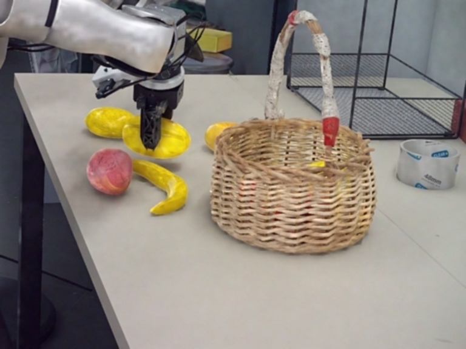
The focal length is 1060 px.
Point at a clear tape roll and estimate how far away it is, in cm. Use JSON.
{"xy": [415, 168], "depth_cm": 148.0}
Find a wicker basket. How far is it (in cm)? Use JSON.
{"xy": [328, 235], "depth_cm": 121.9}
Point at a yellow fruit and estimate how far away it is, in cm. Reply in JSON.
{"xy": [115, 123], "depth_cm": 155.8}
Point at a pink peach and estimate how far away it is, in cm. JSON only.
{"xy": [107, 168], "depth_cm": 132.6}
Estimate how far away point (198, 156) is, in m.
1.535
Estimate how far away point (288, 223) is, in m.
1.212
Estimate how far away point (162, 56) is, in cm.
115.4
